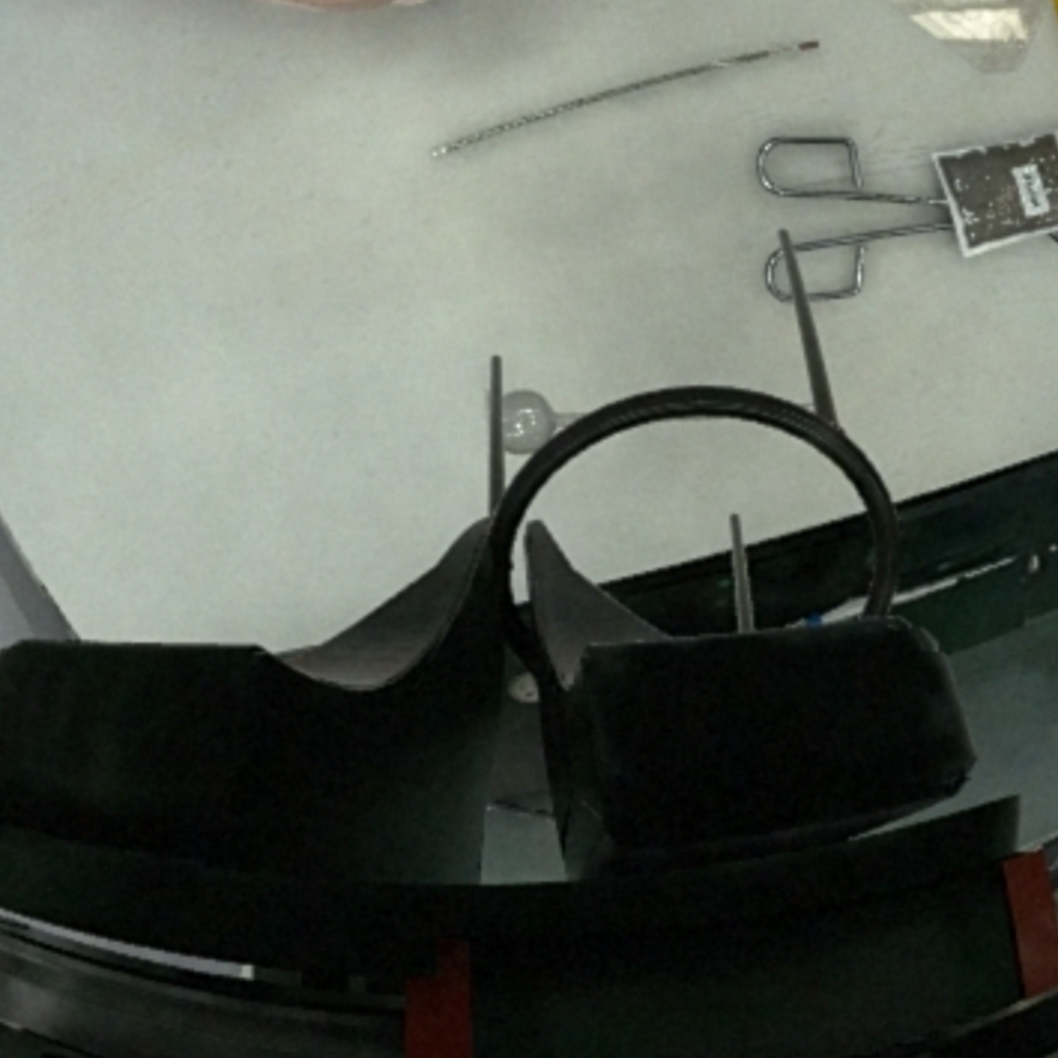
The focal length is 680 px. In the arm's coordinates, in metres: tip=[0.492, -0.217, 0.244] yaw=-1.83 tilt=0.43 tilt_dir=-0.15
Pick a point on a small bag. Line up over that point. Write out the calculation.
Small bag: at (1005, 183)
Going straight down, the gripper lands at: (532, 302)
Gap right in the image ≈ 0.230 m
Gap up in the image ≈ 0.067 m
Image right, in the arm's axes = (cos(yaw), sin(yaw)) = (cos(-1.83), sin(-1.83)) = (-0.256, -0.967)
Image up, in the arm's axes = (-sin(yaw), cos(yaw)) = (0.967, -0.256)
Move = gap right * image right + gap up * image up = 0.230 * (-0.256, -0.967) + 0.067 * (0.967, -0.256) = (0.006, -0.240) m
Goal = tip + move = (0.492, -0.217) + (0.006, -0.240) = (0.498, -0.457) m
Distance to move = sqrt(0.006^2 + (-0.240)^2) = 0.240 m
Already lined up (within 0.02 m)? 0.240 >= 0.02, so no
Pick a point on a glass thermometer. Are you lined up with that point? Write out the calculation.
Glass thermometer: at (682, 73)
Going straight down, the gripper lands at: (532, 302)
Gap right in the image ≈ 0.069 m
Gap up in the image ≈ 0.104 m
Image right, in the arm's axes = (cos(yaw), sin(yaw)) = (cos(-1.83), sin(-1.83)) = (-0.256, -0.967)
Image up, in the arm's axes = (-sin(yaw), cos(yaw)) = (0.967, -0.256)
Move = gap right * image right + gap up * image up = 0.069 * (-0.256, -0.967) + 0.104 * (0.967, -0.256) = (0.083, -0.093) m
Goal = tip + move = (0.492, -0.217) + (0.083, -0.093) = (0.575, -0.310) m
Distance to move = sqrt(0.083^2 + (-0.093)^2) = 0.125 m
Lined up (within 0.02 m)? 0.125 >= 0.02, so no
